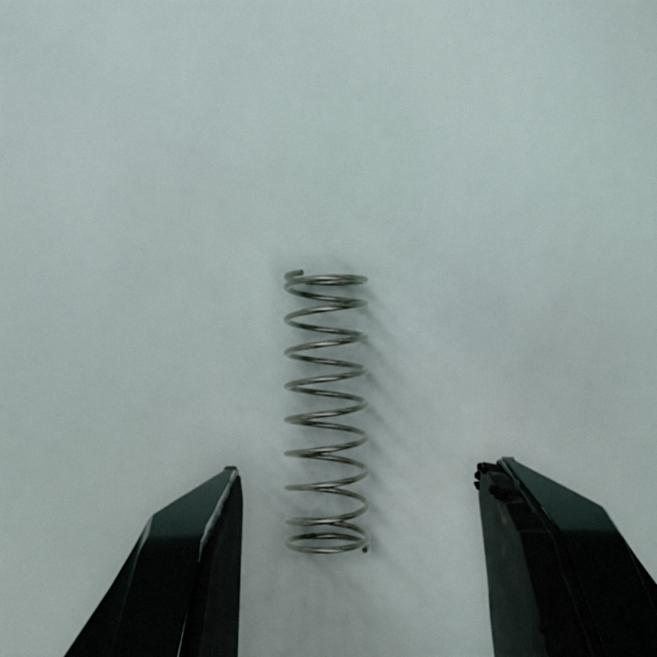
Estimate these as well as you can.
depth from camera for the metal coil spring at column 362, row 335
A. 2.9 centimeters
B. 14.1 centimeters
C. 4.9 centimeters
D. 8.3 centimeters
B. 14.1 centimeters
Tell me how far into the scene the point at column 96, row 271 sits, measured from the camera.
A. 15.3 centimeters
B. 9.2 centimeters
A. 15.3 centimeters
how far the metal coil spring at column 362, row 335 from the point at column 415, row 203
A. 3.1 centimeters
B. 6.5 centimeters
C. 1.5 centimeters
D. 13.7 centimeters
A. 3.1 centimeters
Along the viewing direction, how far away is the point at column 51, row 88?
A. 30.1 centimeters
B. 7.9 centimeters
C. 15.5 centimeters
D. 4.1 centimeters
C. 15.5 centimeters
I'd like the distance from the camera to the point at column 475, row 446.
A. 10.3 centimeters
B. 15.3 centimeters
B. 15.3 centimeters
